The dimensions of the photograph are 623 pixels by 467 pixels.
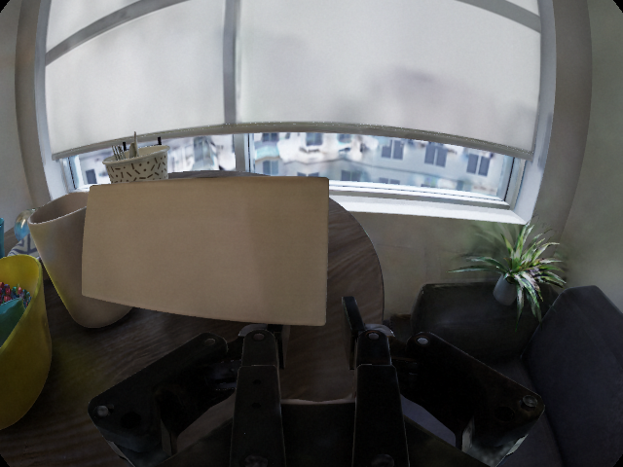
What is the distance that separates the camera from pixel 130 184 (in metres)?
0.108

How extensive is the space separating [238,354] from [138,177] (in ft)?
0.815

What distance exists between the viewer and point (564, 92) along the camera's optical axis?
0.586 meters

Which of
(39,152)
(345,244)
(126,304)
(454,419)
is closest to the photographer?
(454,419)

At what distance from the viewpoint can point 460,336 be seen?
75.5 cm

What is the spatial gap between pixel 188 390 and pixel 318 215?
8.8cm

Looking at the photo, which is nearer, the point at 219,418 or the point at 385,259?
the point at 219,418

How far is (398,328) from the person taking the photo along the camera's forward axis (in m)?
1.008

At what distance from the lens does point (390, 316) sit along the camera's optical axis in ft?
3.595

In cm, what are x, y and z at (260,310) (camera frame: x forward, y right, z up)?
(10.2, -2.1, -3.1)

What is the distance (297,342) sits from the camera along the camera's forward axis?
17.8 centimetres

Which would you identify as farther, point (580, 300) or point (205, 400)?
point (580, 300)

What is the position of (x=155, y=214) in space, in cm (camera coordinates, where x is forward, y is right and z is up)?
(10.6, -7.2, 0.9)

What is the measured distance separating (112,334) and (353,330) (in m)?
0.195

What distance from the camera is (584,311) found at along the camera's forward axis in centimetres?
51.6

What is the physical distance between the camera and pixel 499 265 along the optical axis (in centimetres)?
83.5

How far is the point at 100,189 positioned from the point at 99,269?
43 millimetres
